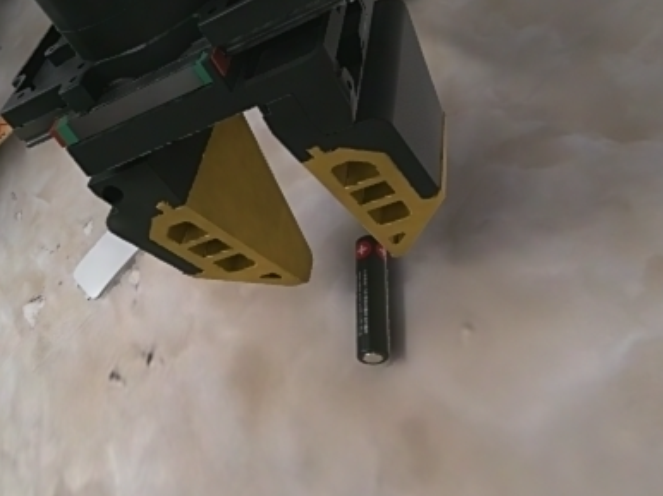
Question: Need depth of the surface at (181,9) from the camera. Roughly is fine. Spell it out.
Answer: Nineteen centimetres

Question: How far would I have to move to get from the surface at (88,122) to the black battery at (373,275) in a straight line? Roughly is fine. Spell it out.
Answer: Ten centimetres

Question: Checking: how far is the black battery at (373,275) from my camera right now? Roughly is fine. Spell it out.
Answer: Twenty-seven centimetres

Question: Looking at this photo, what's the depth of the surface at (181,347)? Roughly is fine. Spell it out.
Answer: Thirty-one centimetres

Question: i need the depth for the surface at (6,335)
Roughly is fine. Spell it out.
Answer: Thirty-seven centimetres

